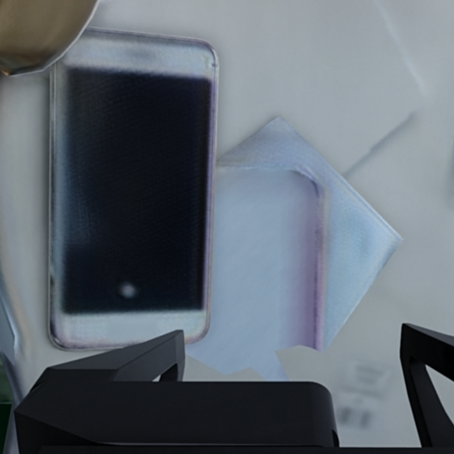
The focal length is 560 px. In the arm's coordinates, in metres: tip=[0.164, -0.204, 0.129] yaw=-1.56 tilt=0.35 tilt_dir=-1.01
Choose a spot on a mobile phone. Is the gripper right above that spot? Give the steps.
Mobile phone: at (130, 142)
Where the gripper would land: (230, 278)
Error right in the picture ≈ -0.052 m
Error up in the picture ≈ 0.076 m
Picture right, in the arm's axes = (cos(yaw), sin(yaw)) = (cos(-1.56), sin(-1.56)) = (0.011, -1.000)
Picture up, in the arm's axes = (-sin(yaw), cos(yaw)) = (1.000, 0.011)
Move = error right × picture right + error up × picture up = -0.052 × (0.011, -1.000) + 0.076 × (1.000, 0.011) = (0.075, 0.053) m
Goal = tip + move = (0.164, -0.204) + (0.075, 0.053) = (0.239, -0.151) m
Length of the move = √(0.075² + 0.053²) = 0.092 m
Lined up (within 0.02 m)? 0.092 ≥ 0.02, so no
